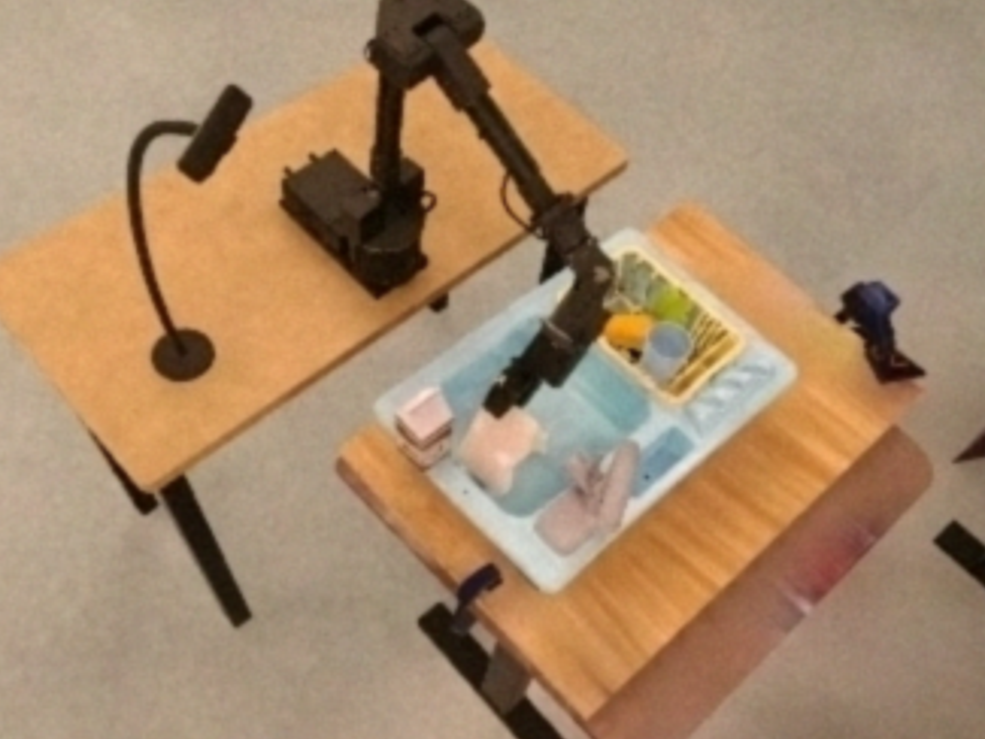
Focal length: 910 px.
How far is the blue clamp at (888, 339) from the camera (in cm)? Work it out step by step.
Physical span ≈ 13.8 cm
Opposite edges: (851, 288), (916, 378)
Span in the image = √((916 − 851)² + (378 − 288)²) = 111 px
Depth = focal length × physical span ÷ span in the image = 910 × 13.8 ÷ 111 = 113.1 cm
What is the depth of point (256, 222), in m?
1.18
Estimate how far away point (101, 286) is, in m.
1.11
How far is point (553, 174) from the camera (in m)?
1.26
